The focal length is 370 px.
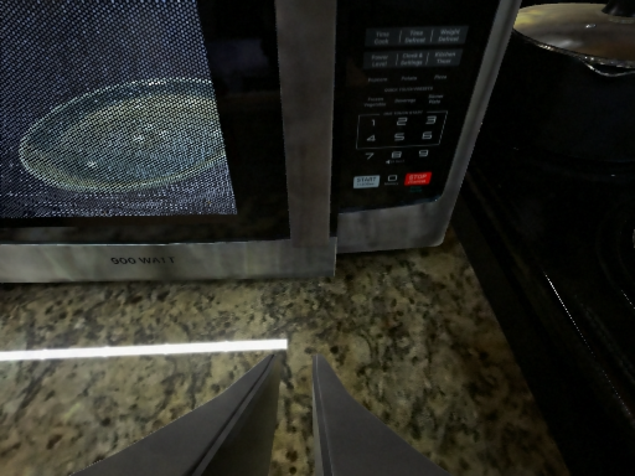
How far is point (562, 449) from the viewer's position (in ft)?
0.788

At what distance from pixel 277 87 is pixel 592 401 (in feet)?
0.860

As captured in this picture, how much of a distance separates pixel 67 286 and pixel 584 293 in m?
0.426

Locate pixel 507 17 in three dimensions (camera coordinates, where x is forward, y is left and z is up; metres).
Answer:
(0.206, -0.107, 0.124)

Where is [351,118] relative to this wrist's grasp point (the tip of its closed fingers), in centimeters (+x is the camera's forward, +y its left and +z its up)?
(13.2, -2.9, 11.6)

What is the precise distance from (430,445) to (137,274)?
0.827ft

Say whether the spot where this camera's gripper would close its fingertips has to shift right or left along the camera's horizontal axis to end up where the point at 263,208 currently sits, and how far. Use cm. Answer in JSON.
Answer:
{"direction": "left", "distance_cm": 3.1}

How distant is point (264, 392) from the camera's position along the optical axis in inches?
3.19

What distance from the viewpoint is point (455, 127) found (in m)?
0.252

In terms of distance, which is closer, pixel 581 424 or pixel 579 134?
pixel 581 424

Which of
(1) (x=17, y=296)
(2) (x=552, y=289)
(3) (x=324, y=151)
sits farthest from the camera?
(1) (x=17, y=296)

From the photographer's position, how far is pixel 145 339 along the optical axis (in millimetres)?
298

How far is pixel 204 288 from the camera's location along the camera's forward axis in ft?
1.098

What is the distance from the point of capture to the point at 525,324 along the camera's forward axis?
274mm

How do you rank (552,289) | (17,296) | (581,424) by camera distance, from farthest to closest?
(17,296) → (552,289) → (581,424)

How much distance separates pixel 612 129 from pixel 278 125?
12.05 inches

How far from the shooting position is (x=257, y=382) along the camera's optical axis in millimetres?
78

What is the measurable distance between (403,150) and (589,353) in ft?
0.572

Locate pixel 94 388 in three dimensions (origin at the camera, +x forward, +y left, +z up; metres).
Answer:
(0.270, 0.164, -0.111)

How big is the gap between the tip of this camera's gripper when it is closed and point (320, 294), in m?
0.222

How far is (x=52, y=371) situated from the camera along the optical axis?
0.279m

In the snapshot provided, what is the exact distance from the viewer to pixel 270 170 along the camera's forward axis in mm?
233

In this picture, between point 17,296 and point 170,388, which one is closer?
point 170,388

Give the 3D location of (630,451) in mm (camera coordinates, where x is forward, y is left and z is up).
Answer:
(198, -169, -116)

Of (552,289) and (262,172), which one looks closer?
(262,172)

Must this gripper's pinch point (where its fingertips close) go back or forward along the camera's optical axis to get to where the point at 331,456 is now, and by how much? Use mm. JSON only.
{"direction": "back", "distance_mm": 63}

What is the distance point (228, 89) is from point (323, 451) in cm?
19.0
